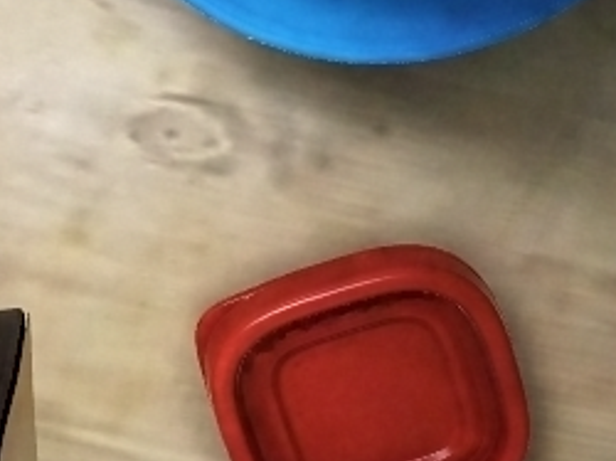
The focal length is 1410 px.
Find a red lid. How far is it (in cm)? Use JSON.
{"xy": [375, 351], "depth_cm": 31.0}
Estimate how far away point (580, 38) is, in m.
0.291
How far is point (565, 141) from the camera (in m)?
0.299
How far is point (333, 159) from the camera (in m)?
0.300
